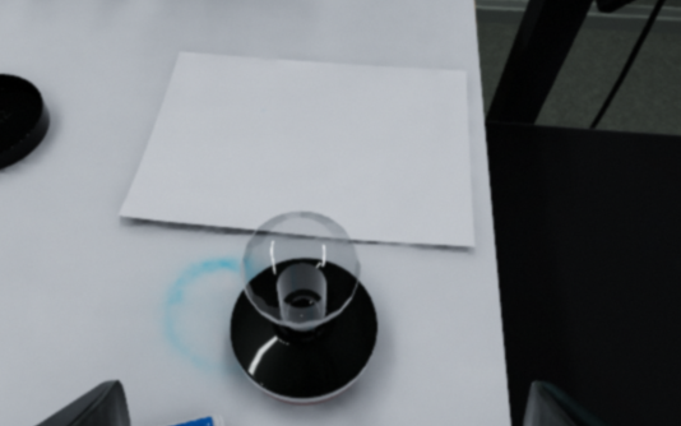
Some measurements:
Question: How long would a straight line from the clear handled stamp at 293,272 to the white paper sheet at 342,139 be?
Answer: About 12.6 centimetres.

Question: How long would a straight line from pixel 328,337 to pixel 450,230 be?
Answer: About 7.6 centimetres.

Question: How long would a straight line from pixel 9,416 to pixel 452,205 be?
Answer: About 18.6 centimetres.

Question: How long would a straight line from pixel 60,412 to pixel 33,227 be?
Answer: About 16.7 centimetres.

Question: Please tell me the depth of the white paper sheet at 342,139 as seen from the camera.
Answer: Somewhere near 26.1 centimetres.

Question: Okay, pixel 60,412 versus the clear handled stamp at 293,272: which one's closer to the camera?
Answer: Pixel 60,412 is nearer.

